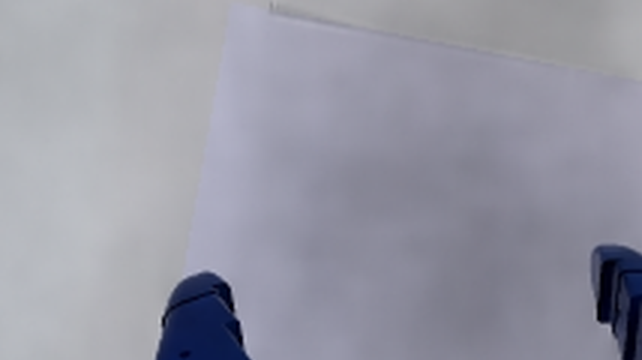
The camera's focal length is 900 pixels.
For this image, determine the depth of the spot at (283, 130).
[1] 3.0 in
[2] 5.0 in
[3] 8.3 in

3

What distance is the spot at (424, 151) from the camera at?
[1] 2.3 in
[2] 1.2 in
[3] 4.3 in
[4] 8.2 in

4

So how far away from us is the spot at (607, 157) in this picture?
[1] 17.1 in
[2] 8.0 in

2

Please report the distance between the lens and the spot at (100, 157).
[1] 15.4 in
[2] 8.5 in

2

Give the depth of the spot at (220, 172) relative to the camera.
[1] 20.1 in
[2] 8.3 in
[3] 12.9 in

2

Give me the range from the camera to the spot at (355, 304).
[1] 14.5 in
[2] 4.7 in
[3] 8.3 in
[4] 2.7 in

3

